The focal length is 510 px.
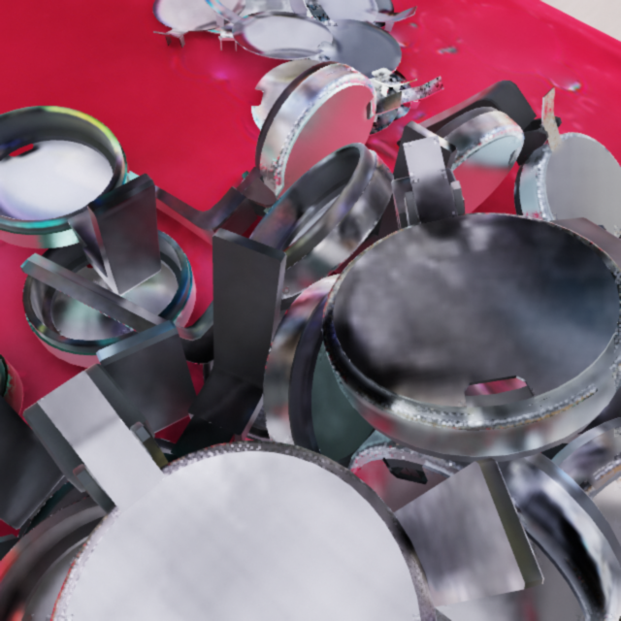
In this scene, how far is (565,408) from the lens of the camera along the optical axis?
0.092 metres

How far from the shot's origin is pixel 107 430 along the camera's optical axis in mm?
102

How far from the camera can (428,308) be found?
0.379 ft

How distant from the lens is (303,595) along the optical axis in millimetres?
90

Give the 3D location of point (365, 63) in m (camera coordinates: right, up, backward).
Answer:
(0.033, 0.149, -0.308)

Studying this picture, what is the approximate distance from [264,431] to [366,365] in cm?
8.8

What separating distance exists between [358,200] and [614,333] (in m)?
0.090

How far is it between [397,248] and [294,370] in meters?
0.042

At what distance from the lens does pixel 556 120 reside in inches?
9.35

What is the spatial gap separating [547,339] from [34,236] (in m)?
0.192

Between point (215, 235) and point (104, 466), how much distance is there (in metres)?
0.062

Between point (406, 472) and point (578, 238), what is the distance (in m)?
0.100

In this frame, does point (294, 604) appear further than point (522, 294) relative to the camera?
No

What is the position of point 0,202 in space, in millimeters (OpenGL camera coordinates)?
(-135, 47, -222)

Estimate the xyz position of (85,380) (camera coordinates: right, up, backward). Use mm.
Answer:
(-45, -14, -101)

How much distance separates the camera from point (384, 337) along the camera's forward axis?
4.44 inches

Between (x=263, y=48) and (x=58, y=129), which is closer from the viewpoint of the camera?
(x=58, y=129)

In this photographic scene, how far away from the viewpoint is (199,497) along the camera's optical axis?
3.91 inches

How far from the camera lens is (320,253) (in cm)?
16.8

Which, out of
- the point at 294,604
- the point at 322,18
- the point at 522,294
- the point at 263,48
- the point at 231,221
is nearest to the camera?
the point at 294,604

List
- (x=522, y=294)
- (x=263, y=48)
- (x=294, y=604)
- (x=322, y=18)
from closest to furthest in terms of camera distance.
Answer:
(x=294, y=604)
(x=522, y=294)
(x=263, y=48)
(x=322, y=18)

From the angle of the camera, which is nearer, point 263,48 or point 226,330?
point 226,330

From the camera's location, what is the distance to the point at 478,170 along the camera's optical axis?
22.2cm
